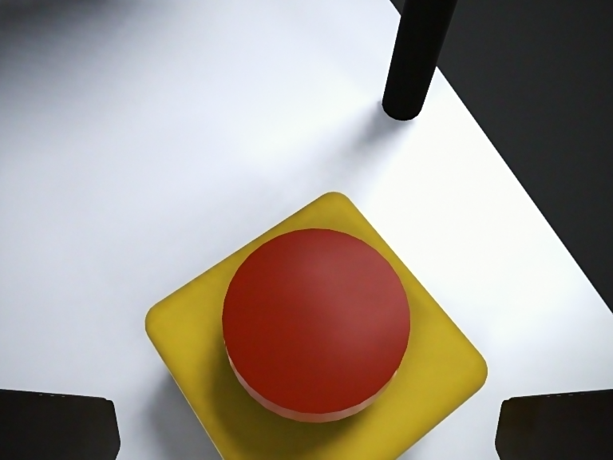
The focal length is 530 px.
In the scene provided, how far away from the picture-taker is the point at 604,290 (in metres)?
0.985

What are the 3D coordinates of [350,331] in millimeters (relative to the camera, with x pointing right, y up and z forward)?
(9, -21, 109)

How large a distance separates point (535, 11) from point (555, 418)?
1394 mm

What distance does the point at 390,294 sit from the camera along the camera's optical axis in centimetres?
11.4

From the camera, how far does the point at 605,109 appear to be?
3.762 feet

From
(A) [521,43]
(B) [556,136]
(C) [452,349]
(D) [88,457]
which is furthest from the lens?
(A) [521,43]

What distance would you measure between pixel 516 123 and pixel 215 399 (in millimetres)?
1137

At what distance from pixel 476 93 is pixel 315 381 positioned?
1.165 metres

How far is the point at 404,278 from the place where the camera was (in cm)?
14.6

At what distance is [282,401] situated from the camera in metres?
0.105

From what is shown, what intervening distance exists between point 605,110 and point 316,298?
4.097 ft

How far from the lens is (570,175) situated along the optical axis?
108.2 centimetres

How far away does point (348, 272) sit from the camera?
0.377ft

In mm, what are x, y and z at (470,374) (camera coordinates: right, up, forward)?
(42, -37, 136)

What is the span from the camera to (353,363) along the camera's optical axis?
10.8 cm

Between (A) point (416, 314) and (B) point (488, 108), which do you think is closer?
(A) point (416, 314)

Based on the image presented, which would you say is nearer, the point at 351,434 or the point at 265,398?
the point at 265,398

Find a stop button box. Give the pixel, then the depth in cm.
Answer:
(370, 336), 11.0 cm
